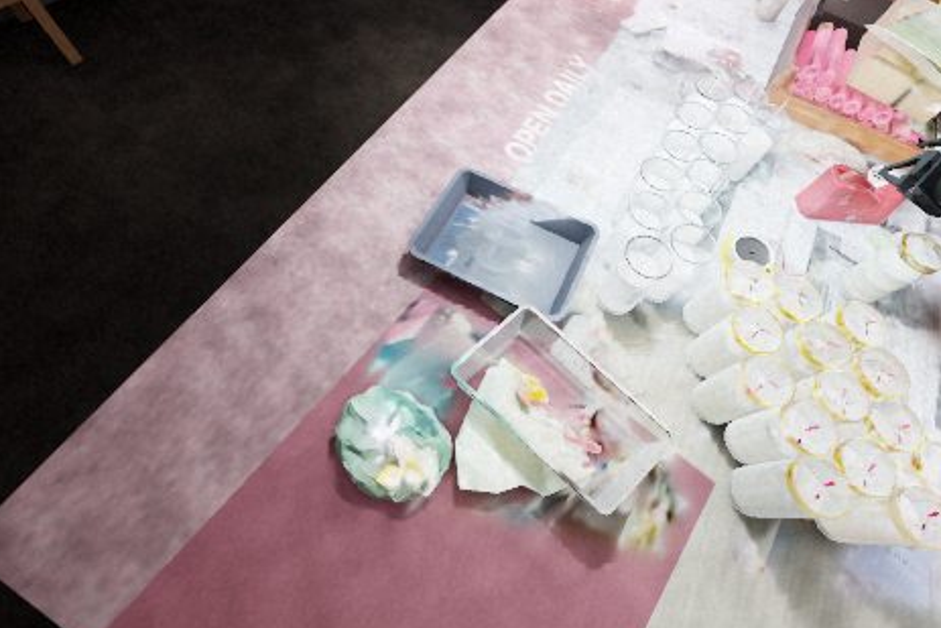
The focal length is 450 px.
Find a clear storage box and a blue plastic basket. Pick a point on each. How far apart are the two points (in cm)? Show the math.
Clear storage box: at (624, 409), depth: about 72.2 cm
Blue plastic basket: at (478, 214), depth: about 90.7 cm
Gap in the image plane: about 42.3 cm
Depth gap = 90.7 - 72.2 = 18.5 cm
Total distance = sqrt(gap in the image plane^2 + depth gap^2) = sqrt(42.3^2 + 18.5^2) = 46.2 cm
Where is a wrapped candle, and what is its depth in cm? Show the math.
Pixel: (826, 496)
Edge pixels: (789, 459), (789, 517)
Size in the image = 517 - 459 = 58 px
Actual size: about 8.1 cm
Distance from the camera = focal length * actual size / size in the image = 450 * 8.1 / 58 = 62.8 cm
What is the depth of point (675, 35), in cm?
125.5
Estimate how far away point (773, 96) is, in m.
1.130
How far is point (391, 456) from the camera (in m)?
0.646
